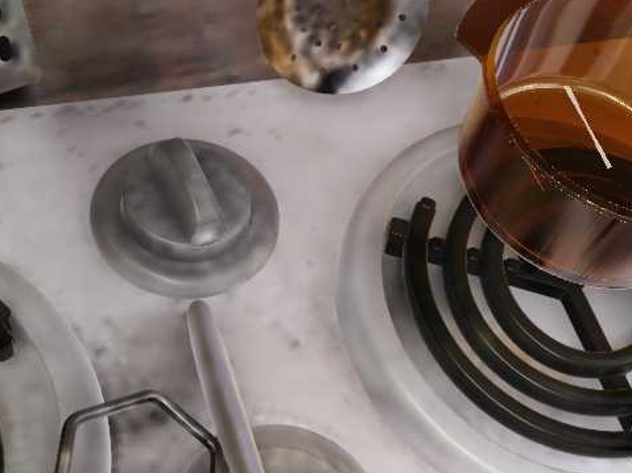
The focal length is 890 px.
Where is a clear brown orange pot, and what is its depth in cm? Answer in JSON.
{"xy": [569, 92], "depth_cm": 28.5}
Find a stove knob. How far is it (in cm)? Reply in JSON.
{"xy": [166, 218], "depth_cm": 24.4}
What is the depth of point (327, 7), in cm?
25.0
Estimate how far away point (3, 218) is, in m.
0.247
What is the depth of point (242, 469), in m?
0.185
